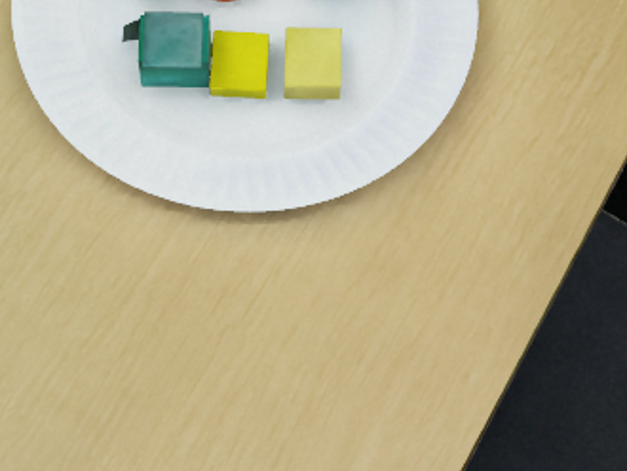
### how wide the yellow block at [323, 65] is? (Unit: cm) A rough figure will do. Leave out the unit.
3

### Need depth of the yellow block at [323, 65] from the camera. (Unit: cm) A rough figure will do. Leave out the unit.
90

